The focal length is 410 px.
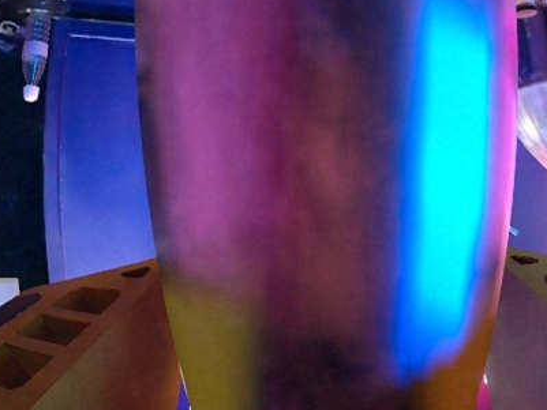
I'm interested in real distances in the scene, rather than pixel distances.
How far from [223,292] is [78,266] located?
1294mm

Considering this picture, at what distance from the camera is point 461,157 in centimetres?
4.9

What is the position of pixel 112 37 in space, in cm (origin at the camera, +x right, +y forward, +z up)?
(-53.7, 119.3, 52.5)

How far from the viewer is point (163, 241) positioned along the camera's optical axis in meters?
0.064

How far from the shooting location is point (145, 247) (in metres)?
1.290

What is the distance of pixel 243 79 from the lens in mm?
48

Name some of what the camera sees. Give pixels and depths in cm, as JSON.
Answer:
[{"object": "smaller silver shaker tin", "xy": [398, 8], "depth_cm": 4.3}, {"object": "clear bottle", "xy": [36, 48], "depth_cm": 103.0}]

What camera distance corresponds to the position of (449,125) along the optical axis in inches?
1.86

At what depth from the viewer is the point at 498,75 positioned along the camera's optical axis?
5.1 centimetres

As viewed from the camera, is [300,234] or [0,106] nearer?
[300,234]

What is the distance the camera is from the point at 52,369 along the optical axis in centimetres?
4.9

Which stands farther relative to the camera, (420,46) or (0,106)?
(0,106)

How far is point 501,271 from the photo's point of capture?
0.201 ft

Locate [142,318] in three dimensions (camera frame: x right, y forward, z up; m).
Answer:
(-0.025, 0.074, -0.022)

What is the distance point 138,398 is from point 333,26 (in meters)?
0.071

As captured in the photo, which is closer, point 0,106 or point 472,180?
point 472,180
